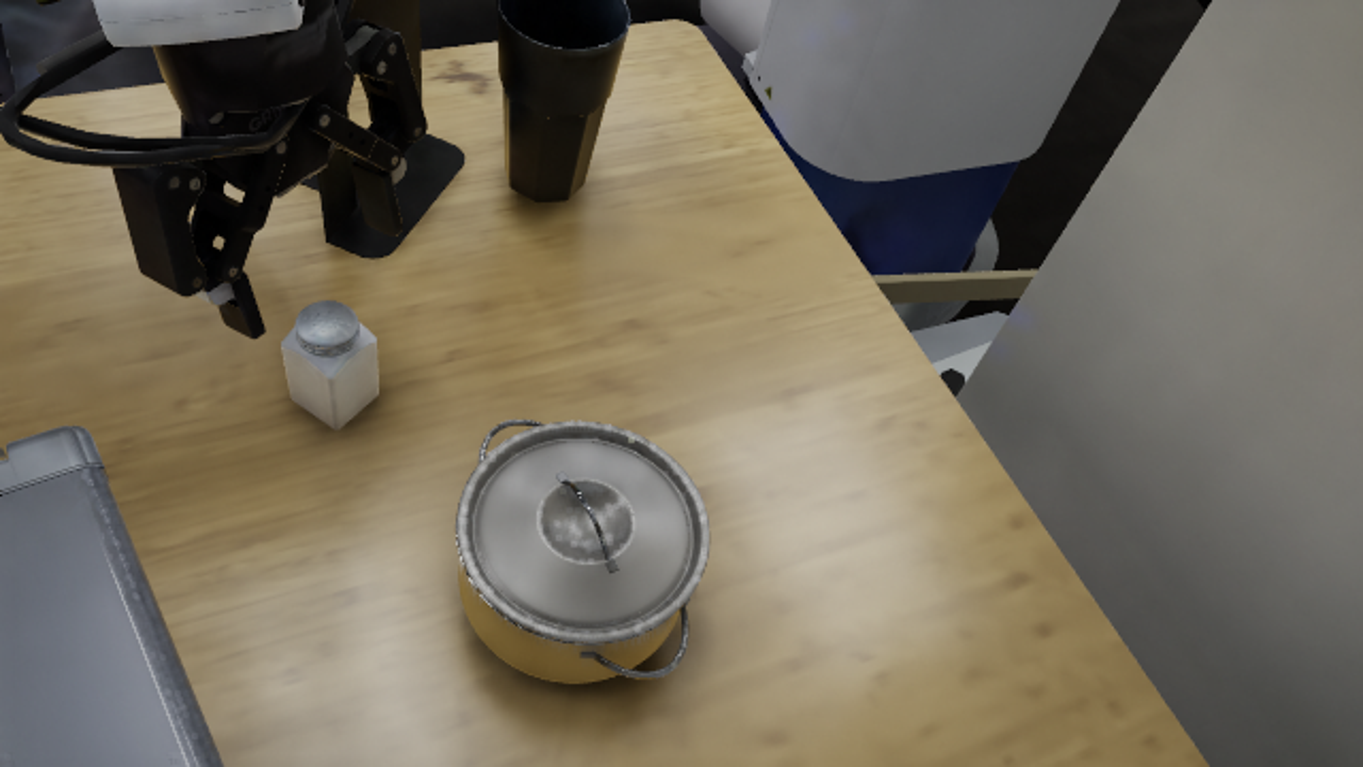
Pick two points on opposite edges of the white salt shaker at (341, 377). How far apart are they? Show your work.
Real span ≈ 4.6 cm
Opposite edges: (287, 379), (378, 376)
Span in pixels = √((378 − 287)² + (379 − 376)²) = 91 px
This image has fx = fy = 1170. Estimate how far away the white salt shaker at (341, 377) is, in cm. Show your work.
Distance = focal length × real span ÷ span in pixels = 1170 × 4.6 ÷ 91 = 59.1 cm
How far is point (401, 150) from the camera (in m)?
0.573
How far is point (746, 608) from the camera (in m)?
0.610
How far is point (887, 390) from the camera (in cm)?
72.0
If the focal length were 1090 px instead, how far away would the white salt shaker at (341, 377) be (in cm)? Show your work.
Distance = focal length × real span ÷ span in pixels = 1090 × 4.6 ÷ 91 = 55.1 cm
